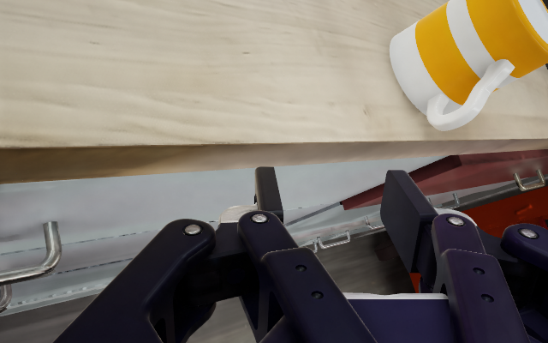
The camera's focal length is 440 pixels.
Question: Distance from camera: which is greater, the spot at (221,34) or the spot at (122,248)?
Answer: the spot at (122,248)

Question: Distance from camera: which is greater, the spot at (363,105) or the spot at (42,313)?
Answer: the spot at (42,313)

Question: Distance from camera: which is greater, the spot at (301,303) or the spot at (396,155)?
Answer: the spot at (396,155)

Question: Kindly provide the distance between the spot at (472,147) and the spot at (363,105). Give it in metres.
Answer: 0.169 m

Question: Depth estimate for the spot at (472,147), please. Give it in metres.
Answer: 0.390 m

